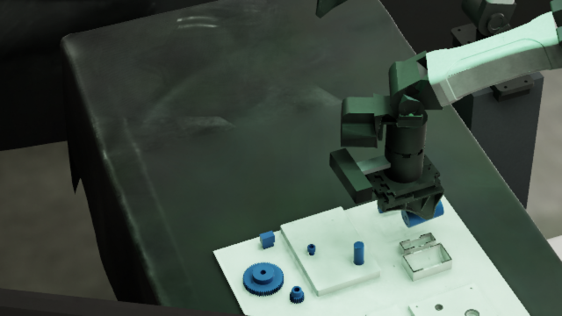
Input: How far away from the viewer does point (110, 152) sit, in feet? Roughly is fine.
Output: 7 feet.
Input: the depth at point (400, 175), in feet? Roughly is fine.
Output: 6 feet.
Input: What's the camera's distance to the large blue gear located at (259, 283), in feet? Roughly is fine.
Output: 6 feet.
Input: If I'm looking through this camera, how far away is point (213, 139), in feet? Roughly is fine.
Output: 7 feet.
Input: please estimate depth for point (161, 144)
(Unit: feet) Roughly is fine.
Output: 7 feet.
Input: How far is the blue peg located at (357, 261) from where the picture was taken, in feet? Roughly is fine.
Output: 6 feet.
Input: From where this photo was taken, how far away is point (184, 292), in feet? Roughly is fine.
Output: 6 feet.
